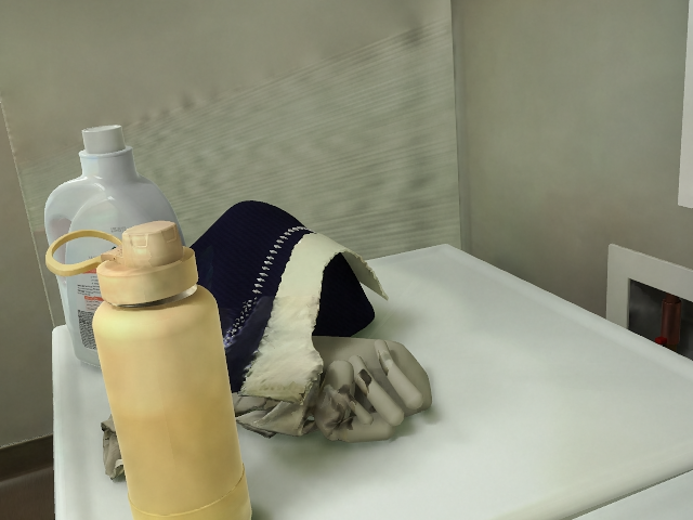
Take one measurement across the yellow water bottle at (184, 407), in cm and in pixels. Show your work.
Real size ≈ 9.0 cm
Endpoints: (112, 420), (232, 400)
Size in pixels = sqrt((232 - 112)^2 + (420 - 400)^2) = 122 px
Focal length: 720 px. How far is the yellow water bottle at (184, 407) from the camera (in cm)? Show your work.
Distance from the camera = focal length * real size / size in pixels = 720 * 9.0 / 122 = 53.1 cm
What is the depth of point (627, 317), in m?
1.073
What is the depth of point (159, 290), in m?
0.507
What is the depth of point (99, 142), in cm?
83.6
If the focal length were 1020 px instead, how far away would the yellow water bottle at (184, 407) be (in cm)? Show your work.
Distance from the camera = focal length * real size / size in pixels = 1020 * 9.0 / 122 = 75.2 cm
